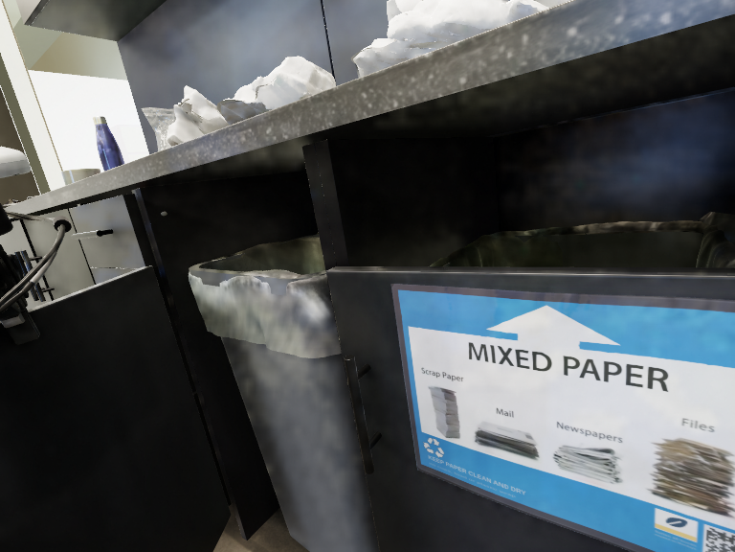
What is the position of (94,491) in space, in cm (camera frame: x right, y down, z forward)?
(-38.2, 30.1, 51.8)

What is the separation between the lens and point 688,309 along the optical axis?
0.809 ft

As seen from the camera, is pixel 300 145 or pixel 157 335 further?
pixel 157 335

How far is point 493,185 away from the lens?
863 millimetres

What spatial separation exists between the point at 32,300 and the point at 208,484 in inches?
41.78

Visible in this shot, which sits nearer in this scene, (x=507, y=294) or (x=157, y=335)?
(x=507, y=294)

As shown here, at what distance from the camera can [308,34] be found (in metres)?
1.06

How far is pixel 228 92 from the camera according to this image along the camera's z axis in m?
1.32

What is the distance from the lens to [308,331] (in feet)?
1.74

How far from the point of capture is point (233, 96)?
51.54 inches

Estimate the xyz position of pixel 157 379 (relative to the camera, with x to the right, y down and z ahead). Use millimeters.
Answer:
(-380, 186, 669)

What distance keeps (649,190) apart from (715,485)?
2.055 feet

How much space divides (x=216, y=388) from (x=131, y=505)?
258mm

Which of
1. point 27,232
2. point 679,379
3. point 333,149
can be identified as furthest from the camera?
point 27,232

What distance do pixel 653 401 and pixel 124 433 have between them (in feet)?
2.25

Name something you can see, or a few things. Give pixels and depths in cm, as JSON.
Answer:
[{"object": "blue bottle", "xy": [102, 134], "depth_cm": 127.2}, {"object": "drawer", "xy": [113, 239], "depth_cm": 75.6}]

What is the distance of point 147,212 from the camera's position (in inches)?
26.93

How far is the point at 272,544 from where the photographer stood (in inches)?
33.86
